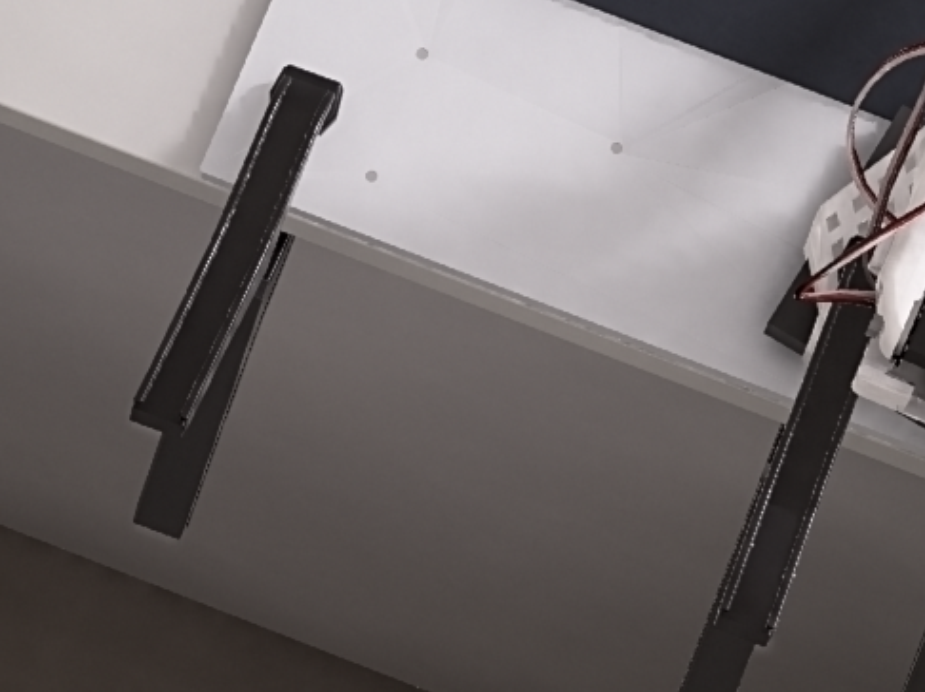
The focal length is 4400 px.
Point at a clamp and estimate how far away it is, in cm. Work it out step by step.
Location: (198, 388)
Endpoints: (138, 524), (306, 70)
Size in pixels = √((306 - 138)² + (524 - 70)²) = 484 px
Real size ≈ 16.2 cm
Depth = focal length · real size / size in pixels = 4400 · 16.2 / 484 = 147.3 cm
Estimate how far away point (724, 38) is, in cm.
145.1
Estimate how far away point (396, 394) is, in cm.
167.5
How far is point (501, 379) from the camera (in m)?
1.612
